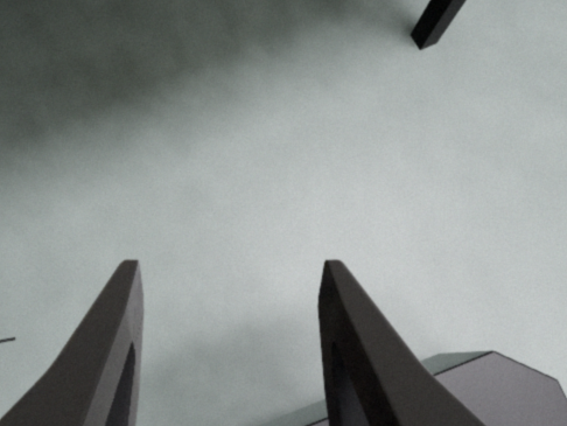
(1) What's the distance from my viewpoint to the spot at pixel (270,28)? Reply in plain English.
Solution: It's 122.6 centimetres away.
(2) What's the depth of the spot at pixel (225,93) in this frame? Reply in plain English.
Solution: The spot at pixel (225,93) sits about 118.1 centimetres away.
(3) Quick check: how far is the spot at pixel (159,241) from the spot at pixel (181,138)? Reply in plain English.
Solution: Approximately 20.6 centimetres.
(4) Give me the depth of the spot at pixel (473,319). Reply in plain English.
Solution: 112.7 centimetres, roughly.
(5) Compute the depth of the spot at pixel (295,82) in camera coordinates. Reply in plain English.
Solution: About 120.3 centimetres.
(6) Determine whether the spot at pixel (159,241) is positioned at a distance of less than 200 centimetres from the camera. Answer yes or no.
Solution: Yes.
(7) From where this photo was taken, how far away is the spot at pixel (181,138)? Reply in plain English.
Solution: Looks like 114.9 centimetres.
